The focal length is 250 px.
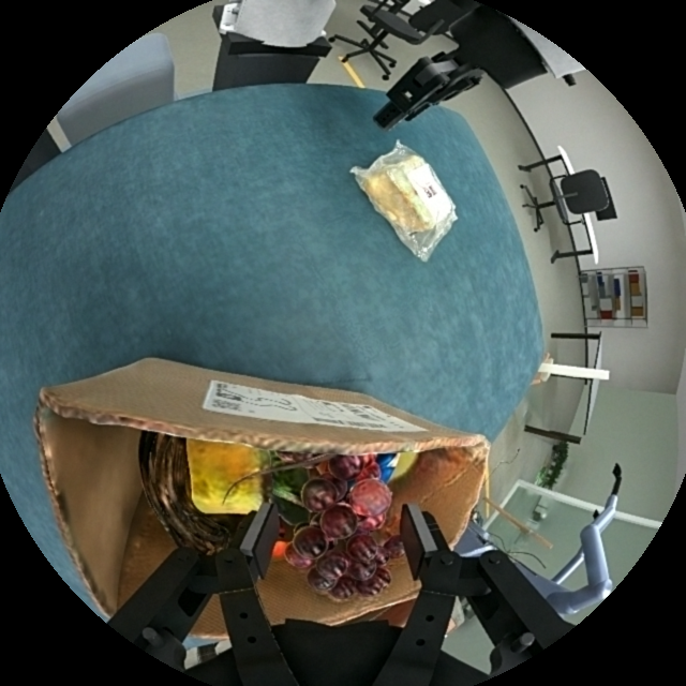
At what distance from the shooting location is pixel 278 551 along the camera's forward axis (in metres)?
0.142

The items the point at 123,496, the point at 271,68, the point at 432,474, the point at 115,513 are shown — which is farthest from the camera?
the point at 271,68

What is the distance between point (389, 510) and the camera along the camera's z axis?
0.196 m

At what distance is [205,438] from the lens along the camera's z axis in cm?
6.4

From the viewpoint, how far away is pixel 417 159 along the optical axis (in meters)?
0.240

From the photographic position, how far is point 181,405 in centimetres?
8.5

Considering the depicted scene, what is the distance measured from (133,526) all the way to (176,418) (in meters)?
0.161

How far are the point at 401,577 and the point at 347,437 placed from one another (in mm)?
153

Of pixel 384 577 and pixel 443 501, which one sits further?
pixel 443 501

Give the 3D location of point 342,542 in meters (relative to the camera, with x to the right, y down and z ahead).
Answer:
(0.000, 0.175, 0.173)

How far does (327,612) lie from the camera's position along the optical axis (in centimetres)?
9.4

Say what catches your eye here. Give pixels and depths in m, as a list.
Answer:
- plastic wrapped bread (413, 182): 0.237 m
- dark coiled cord (177, 444): 0.178 m

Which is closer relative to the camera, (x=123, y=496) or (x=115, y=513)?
(x=115, y=513)

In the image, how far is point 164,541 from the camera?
0.110 meters

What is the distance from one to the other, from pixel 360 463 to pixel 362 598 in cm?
11.1

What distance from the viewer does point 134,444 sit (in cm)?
14.2

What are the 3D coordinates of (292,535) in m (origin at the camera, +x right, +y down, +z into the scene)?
(-0.044, 0.166, 0.171)

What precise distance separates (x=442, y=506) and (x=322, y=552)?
10.8cm
